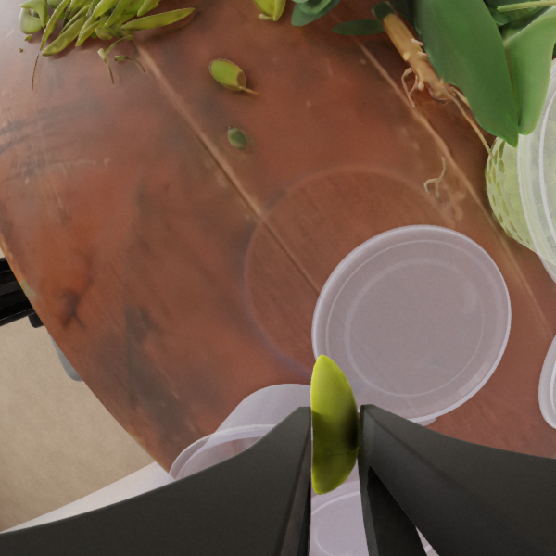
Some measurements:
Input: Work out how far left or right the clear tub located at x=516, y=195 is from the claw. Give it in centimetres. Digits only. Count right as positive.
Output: +8.6
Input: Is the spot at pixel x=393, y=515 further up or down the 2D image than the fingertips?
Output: down
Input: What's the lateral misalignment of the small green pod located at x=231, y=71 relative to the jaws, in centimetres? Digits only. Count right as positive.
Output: -4.8
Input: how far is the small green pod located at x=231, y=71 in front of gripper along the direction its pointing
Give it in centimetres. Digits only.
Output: 11.9
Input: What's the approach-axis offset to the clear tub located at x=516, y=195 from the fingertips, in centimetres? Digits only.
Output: 7.2
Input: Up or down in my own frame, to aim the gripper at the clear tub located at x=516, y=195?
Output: up
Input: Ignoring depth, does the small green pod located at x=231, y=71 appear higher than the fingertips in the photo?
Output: yes
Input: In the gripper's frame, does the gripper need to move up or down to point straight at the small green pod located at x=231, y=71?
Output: up
